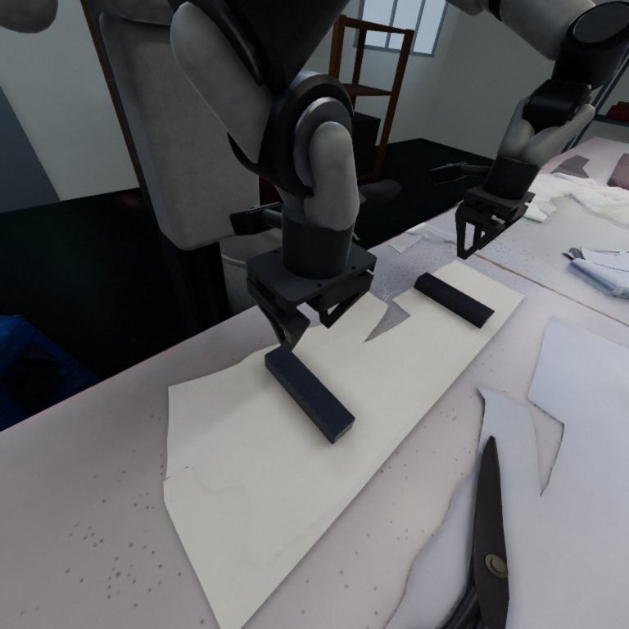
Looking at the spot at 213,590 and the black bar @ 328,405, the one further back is the black bar @ 328,405.
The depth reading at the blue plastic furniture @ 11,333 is 83.9 centimeters.
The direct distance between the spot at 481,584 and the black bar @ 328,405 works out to 20.6 centimeters.
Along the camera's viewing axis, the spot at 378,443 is 34.6 centimeters out.
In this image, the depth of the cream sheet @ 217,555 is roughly 25.9 centimeters.
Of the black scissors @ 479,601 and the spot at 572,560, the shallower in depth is the black scissors @ 479,601.
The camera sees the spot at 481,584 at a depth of 25.2 centimeters.
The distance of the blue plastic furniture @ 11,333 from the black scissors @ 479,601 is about 121.0 centimeters.
